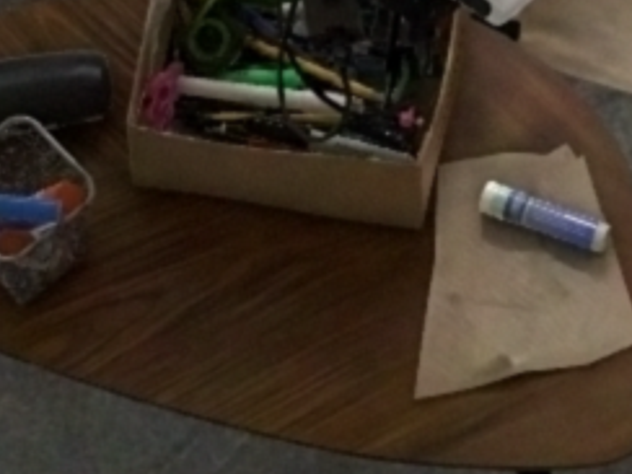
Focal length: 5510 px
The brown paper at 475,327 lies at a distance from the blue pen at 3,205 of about 38 centimeters.
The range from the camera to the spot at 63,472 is 468 centimeters.
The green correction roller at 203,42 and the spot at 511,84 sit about 25 centimeters from each other.
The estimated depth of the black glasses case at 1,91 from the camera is 428 centimeters.
